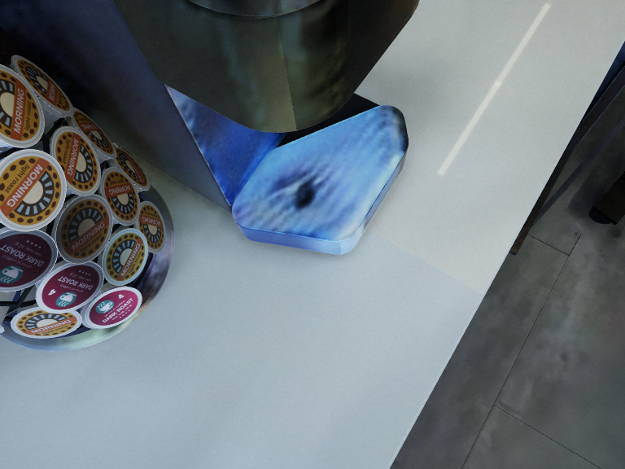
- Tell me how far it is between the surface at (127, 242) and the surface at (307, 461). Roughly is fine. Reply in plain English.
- About 25 cm, straight-line.
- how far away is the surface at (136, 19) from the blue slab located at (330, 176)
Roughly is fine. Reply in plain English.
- It comes to 25 cm.
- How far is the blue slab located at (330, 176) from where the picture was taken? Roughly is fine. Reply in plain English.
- Maybe 48 cm.
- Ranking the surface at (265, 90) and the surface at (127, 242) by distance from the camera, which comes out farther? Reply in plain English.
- The surface at (127, 242).
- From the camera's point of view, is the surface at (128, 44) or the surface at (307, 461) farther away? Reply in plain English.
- The surface at (307, 461) is deeper.
